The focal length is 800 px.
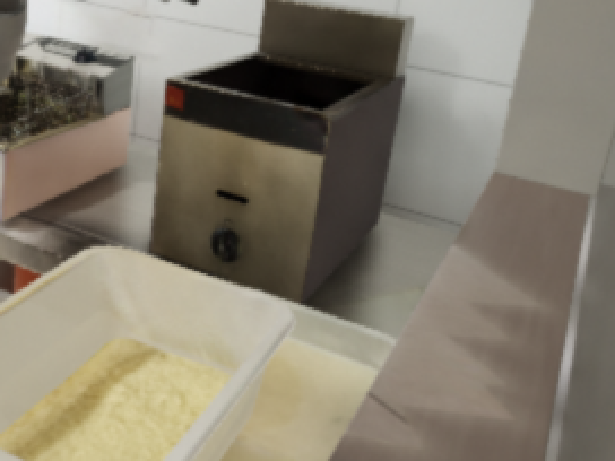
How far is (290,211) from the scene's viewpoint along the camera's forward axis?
1283mm

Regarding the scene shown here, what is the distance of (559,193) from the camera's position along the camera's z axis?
39.80 inches

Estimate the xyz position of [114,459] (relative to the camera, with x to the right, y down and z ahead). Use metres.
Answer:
(-0.175, 0.204, 0.729)

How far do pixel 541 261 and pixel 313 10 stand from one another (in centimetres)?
87.5

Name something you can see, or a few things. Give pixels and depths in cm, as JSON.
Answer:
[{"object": "fryer basket", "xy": [12, 107], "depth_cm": 166.7}, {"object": "steel fryer", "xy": [276, 118], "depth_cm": 123.9}]

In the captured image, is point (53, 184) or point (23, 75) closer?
point (53, 184)

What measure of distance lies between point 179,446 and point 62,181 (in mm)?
1058

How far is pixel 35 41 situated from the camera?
1.744 metres

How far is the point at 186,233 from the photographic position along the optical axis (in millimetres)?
1369

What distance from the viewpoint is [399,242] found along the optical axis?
165.4cm

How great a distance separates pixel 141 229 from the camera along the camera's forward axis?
151.5cm

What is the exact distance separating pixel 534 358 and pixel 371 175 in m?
0.929

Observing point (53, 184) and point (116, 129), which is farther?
point (116, 129)

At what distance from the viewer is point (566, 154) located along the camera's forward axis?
1.012 metres

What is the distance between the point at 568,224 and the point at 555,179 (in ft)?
0.408

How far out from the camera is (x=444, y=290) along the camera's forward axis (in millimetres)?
722

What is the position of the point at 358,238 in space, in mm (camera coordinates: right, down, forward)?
(92, 11, 1587)
